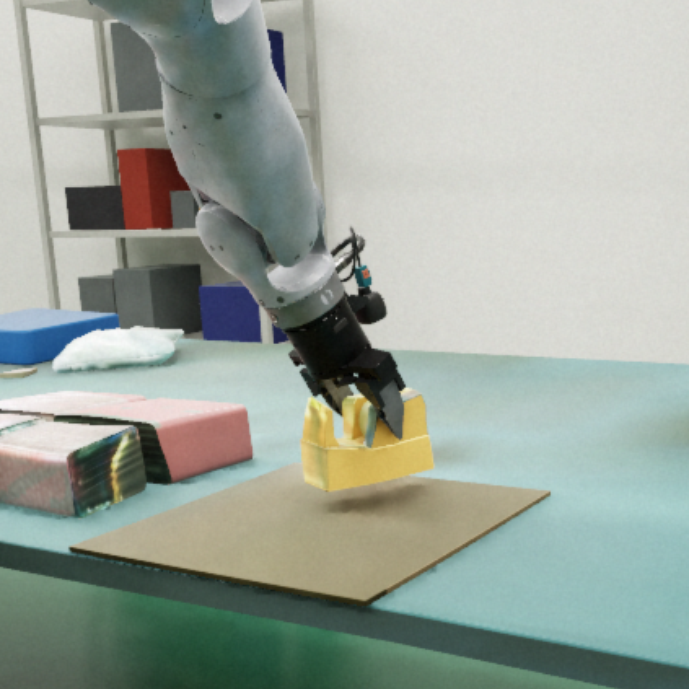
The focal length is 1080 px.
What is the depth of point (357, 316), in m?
1.076
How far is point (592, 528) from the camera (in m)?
1.016
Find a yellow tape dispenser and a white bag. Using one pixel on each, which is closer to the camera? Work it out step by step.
Yellow tape dispenser: pixel (342, 460), depth ≈ 105.9 cm
White bag: pixel (132, 349), depth ≈ 208.3 cm
Depths: 105.9 < 208.3
Closer: yellow tape dispenser
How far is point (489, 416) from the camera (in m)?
1.547
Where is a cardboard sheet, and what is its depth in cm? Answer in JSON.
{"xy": [391, 522], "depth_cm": 103.3}
